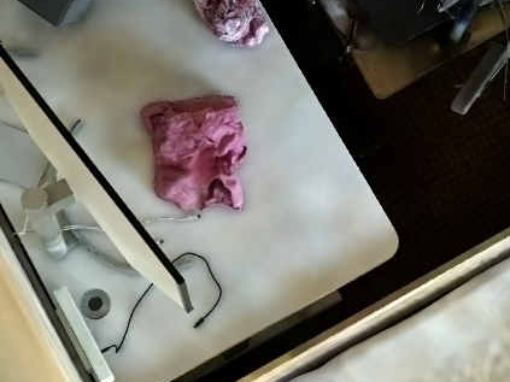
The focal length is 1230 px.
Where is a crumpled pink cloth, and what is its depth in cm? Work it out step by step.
Pixel: (193, 130)
Opposite edges: (190, 99), (202, 210)
Size in the image = sqrt((202 - 190)^2 + (210 - 99)^2) = 112 px
Actual size ≈ 25.1 cm
Depth = focal length * actual size / size in the image = 1230 * 25.1 / 112 = 275.7 cm
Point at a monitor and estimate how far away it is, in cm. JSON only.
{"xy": [42, 222], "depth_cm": 234.4}
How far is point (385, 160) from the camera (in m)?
3.756
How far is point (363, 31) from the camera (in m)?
3.050
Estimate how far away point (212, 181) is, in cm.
267.7
